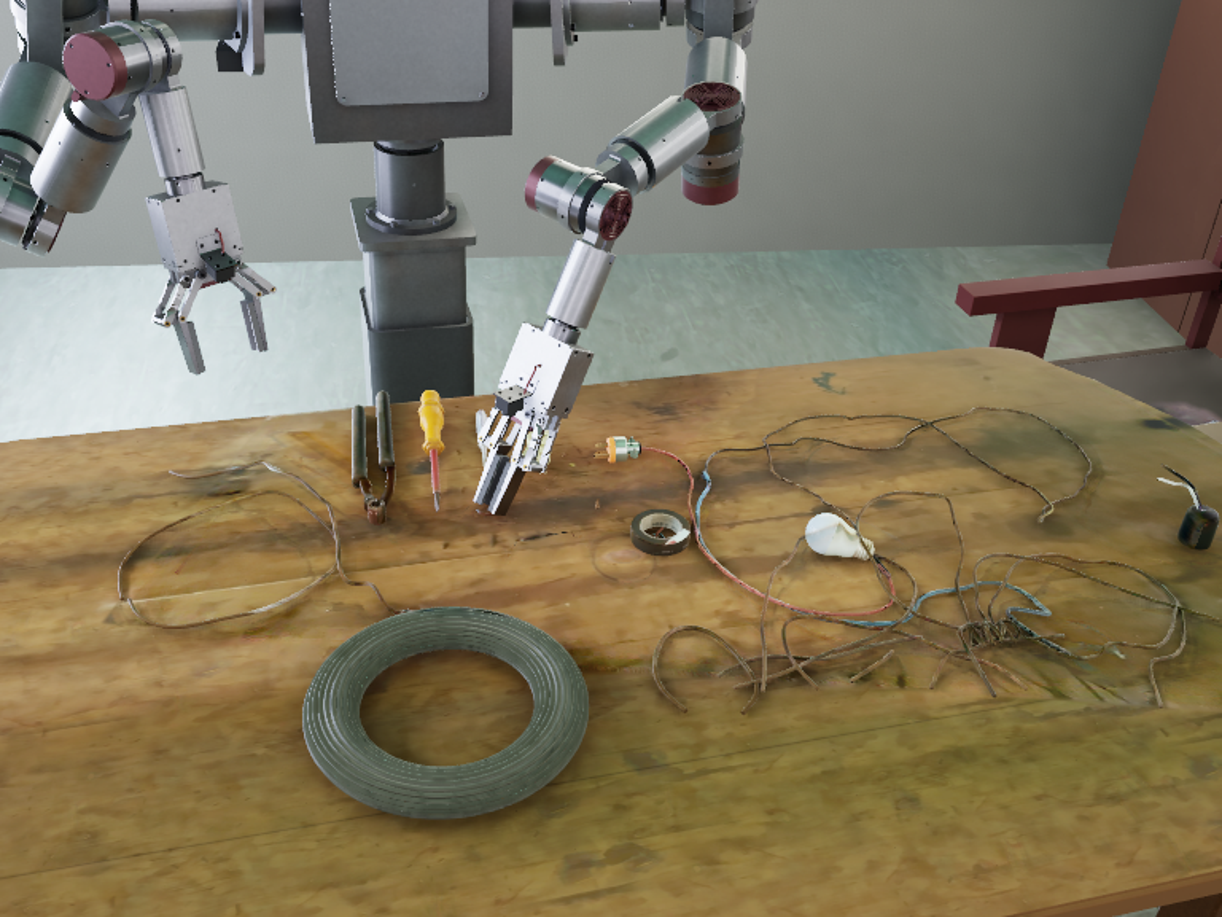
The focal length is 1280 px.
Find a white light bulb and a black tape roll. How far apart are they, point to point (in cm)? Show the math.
White light bulb: at (825, 530), depth ≈ 142.5 cm
Black tape roll: at (638, 522), depth ≈ 145.8 cm
Difference in the image plane ≈ 20.6 cm
Depth difference = 145.8 - 142.5 = 3.3 cm
Distance = √(difference in the image plane² + depth difference²) = √(20.6² + 3.3²) = 20.9 cm
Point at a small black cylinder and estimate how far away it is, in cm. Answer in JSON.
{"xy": [1198, 527], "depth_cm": 147.6}
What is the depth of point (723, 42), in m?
1.702
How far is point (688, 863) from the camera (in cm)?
109.0
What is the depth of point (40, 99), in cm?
149.5
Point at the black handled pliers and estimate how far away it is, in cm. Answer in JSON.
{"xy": [382, 414], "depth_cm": 162.4}
